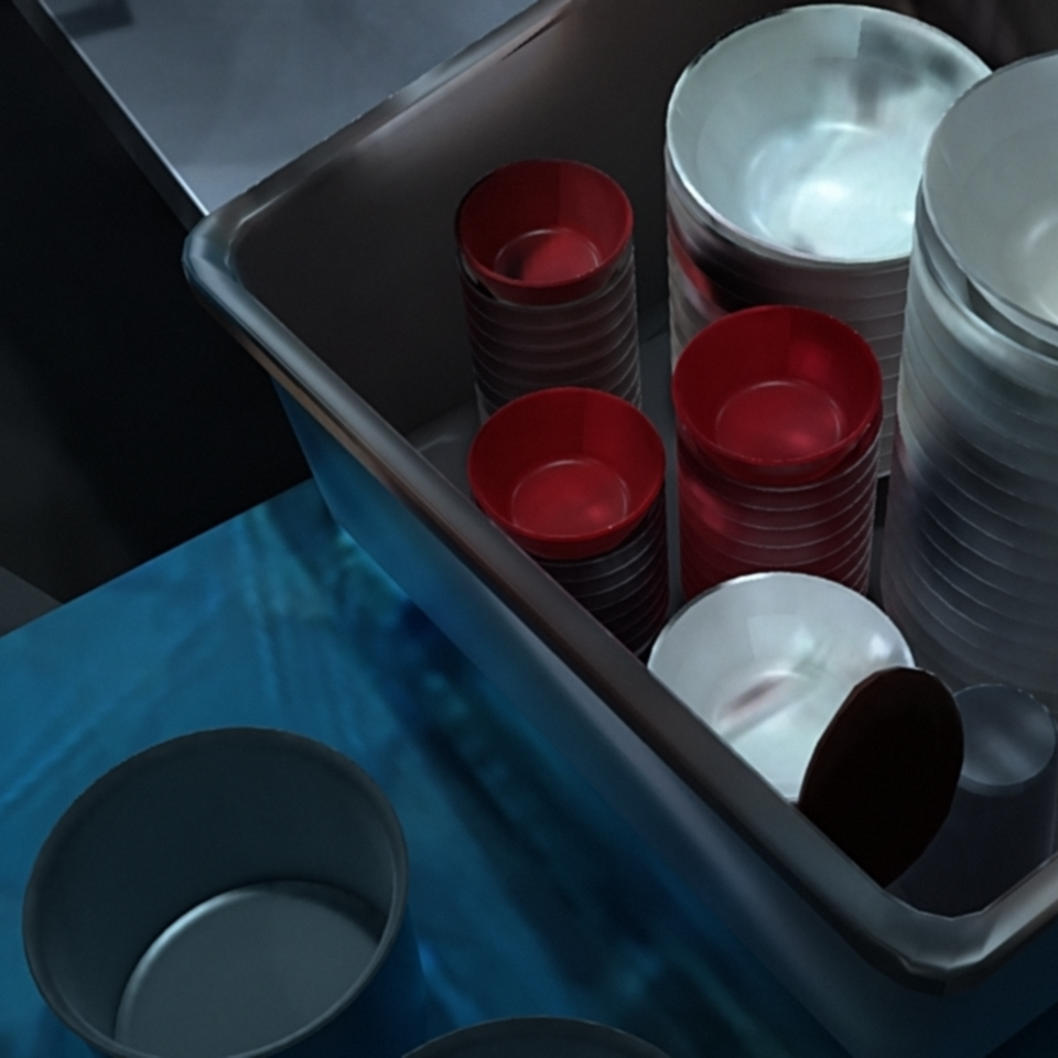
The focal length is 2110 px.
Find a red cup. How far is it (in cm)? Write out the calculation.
Position in the image: (578, 209)
Edges: (454, 231), (631, 231)
Apparent size = 631 - 454 = 177 px
Actual size ≈ 7.5 cm
Depth = focal length × actual size / apparent size = 2110 × 7.5 / 177 = 89.4 cm
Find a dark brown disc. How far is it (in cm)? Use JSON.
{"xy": [897, 726], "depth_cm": 70.9}
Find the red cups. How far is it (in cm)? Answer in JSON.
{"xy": [562, 450], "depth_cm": 91.7}
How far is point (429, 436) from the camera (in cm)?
104.7
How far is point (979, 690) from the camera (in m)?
0.835
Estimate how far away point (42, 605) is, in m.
1.671
